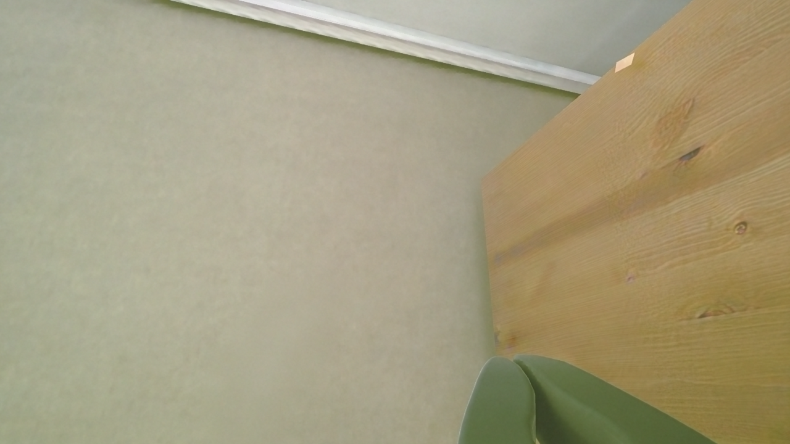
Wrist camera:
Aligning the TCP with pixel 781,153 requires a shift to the right.
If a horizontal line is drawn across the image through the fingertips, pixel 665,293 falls above it.
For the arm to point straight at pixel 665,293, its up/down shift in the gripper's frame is 3.5 centimeters down.
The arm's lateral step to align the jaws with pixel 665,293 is 20.2 centimeters right.
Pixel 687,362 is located 32.8 centimeters from the end effector's fingertips.
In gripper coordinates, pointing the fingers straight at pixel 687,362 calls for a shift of 20.6 centimeters right and 8.6 centimeters down.
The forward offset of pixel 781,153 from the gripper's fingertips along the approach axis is 20.1 centimeters.
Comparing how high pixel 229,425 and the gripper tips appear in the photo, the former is lower.
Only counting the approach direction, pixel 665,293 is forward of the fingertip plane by 27.1 centimeters.
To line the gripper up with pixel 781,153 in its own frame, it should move 24.2 centimeters right and 8.3 centimeters up.
